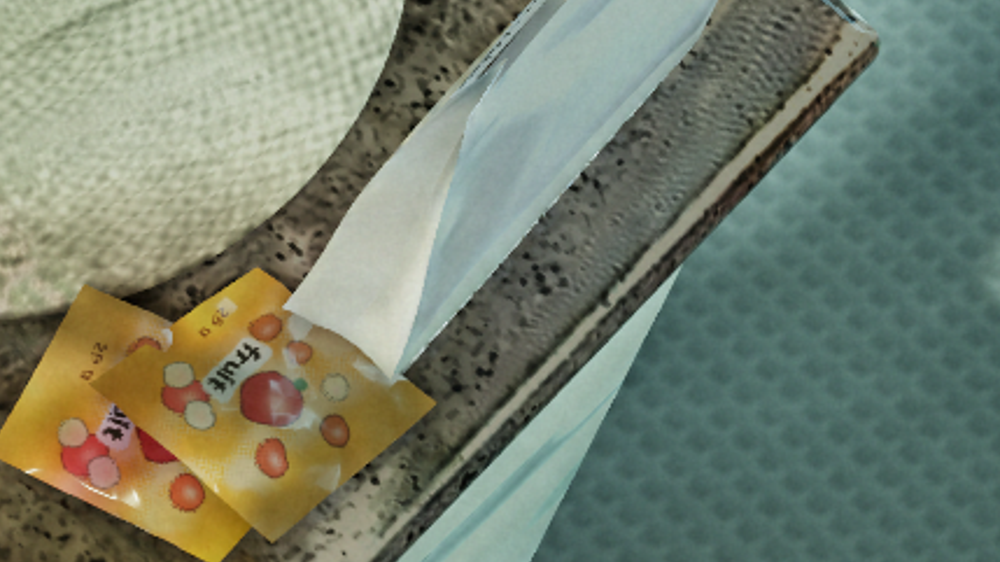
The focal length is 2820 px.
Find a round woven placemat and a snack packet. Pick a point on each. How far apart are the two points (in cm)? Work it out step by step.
Round woven placemat: at (234, 66), depth ≈ 125.2 cm
Snack packet: at (285, 420), depth ≈ 118.4 cm
Gap across the image ≈ 16.0 cm
Depth gap = 125.2 − 118.4 = 6.8 cm
Straight-line distance = √(gap across the image² + depth gap²) = √(16.0² + 6.8²) = 17.4 cm
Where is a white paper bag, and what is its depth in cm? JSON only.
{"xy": [378, 290], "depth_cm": 119.7}
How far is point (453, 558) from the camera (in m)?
1.58
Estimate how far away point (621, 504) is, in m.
2.22
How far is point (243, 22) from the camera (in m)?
1.26
